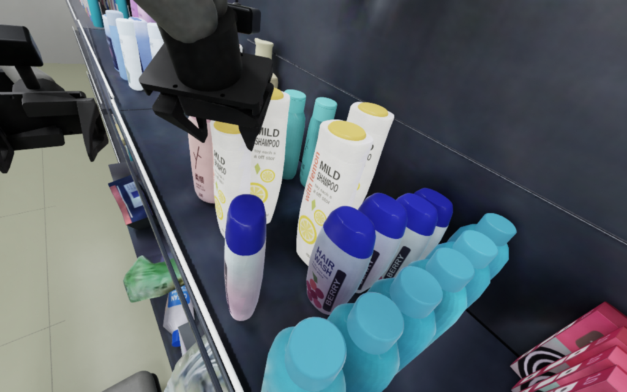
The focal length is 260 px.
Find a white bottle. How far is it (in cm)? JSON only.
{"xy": [338, 269], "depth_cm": 27.8}
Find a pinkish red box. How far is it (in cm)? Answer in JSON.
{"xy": [597, 320], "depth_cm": 25.7}
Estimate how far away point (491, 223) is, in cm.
29.2
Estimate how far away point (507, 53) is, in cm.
27.9
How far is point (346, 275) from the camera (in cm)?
27.7
